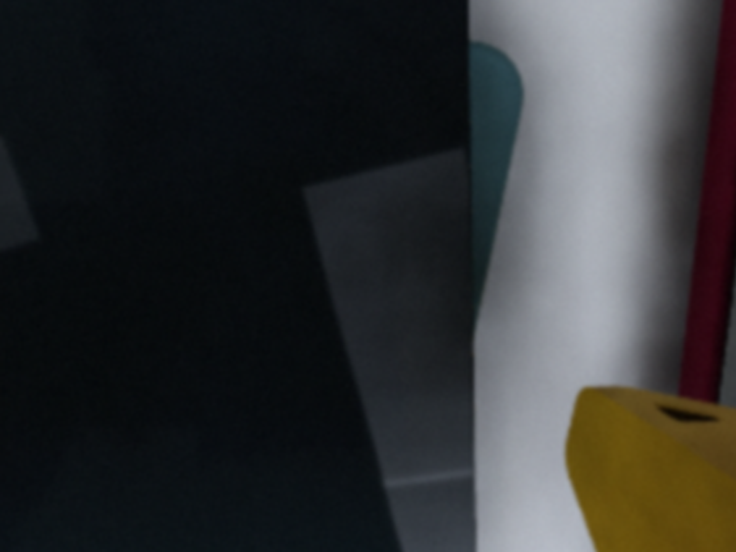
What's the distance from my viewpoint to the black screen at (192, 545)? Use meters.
0.108 m
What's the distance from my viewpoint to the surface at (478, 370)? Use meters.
0.131 m
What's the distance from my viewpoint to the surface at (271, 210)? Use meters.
0.095 m
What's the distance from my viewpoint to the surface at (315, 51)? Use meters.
0.091 m
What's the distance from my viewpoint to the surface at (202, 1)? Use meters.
0.085 m
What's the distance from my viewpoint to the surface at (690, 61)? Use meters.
0.123 m
